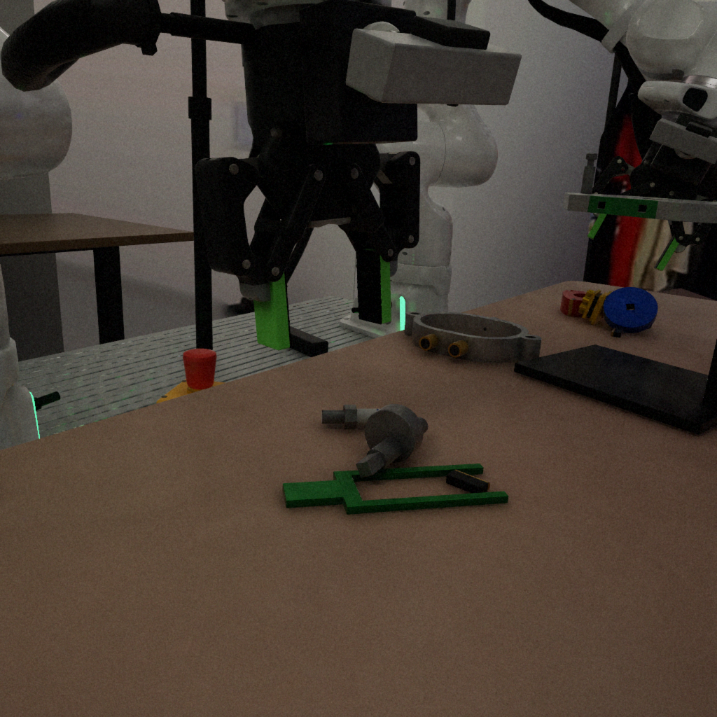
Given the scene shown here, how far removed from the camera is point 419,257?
1.127 meters

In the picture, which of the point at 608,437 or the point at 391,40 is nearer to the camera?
the point at 391,40

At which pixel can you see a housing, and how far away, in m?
(461, 343), 0.628 m

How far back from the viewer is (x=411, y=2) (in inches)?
41.39

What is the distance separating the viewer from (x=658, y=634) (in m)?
0.266

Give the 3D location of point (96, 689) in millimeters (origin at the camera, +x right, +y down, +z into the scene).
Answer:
(-94, 118, 223)

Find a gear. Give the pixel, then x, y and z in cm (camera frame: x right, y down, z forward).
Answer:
(594,302), at (31.0, -7.4, 82.4)

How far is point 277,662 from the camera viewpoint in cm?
24.0

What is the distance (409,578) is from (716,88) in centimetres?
72.3

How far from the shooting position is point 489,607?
0.277m

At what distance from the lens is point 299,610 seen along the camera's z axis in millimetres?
268

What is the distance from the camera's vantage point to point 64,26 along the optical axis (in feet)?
0.908

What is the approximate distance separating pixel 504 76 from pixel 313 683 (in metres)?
0.261

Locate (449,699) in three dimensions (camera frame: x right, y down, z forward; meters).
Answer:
(0.033, 0.124, 0.227)

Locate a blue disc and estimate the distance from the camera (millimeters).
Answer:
[620, 302], 805 millimeters

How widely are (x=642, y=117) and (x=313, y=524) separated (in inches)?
28.11

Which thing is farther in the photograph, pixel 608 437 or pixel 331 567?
pixel 608 437

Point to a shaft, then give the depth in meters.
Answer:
(392, 437), 0.400 meters

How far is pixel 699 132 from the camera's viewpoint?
683 millimetres

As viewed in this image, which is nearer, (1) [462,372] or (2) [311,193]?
(2) [311,193]

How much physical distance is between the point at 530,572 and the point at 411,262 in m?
0.877

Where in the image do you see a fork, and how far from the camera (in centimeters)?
[300, 492], 35.4 centimeters
